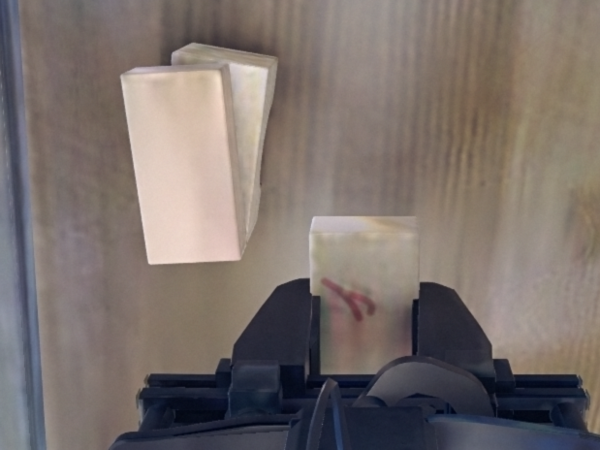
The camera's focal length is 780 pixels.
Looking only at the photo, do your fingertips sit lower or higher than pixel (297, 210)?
lower
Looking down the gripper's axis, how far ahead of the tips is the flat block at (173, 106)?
~26mm
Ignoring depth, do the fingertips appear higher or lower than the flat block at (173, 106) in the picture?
lower
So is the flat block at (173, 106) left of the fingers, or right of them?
left
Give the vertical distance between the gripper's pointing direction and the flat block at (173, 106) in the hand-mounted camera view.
up 56mm
